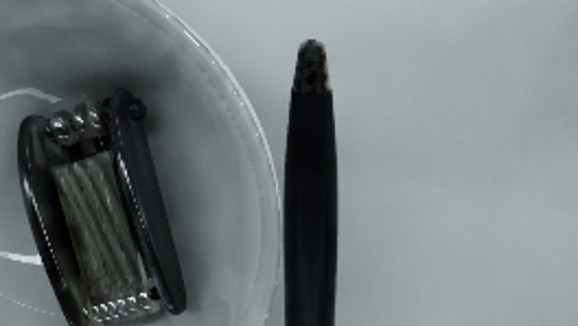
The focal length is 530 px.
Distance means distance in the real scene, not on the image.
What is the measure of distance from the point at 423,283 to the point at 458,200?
0.040m

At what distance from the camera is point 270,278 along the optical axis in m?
0.146

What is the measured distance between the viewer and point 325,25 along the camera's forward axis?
0.702 ft

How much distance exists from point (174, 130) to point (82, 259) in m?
0.059

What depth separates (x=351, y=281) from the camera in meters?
0.234

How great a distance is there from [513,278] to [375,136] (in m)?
0.089

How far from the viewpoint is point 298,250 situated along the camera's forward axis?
82 millimetres

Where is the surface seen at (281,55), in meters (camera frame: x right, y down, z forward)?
(-0.003, -0.044, 0.217)

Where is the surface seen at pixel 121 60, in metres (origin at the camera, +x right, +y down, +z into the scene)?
(-0.063, -0.038, 0.201)

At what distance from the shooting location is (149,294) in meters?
0.195

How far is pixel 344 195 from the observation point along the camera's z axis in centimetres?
22.7

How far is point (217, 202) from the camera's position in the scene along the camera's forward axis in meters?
0.209

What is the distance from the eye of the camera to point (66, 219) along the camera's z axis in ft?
0.626

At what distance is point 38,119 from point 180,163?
0.055 metres
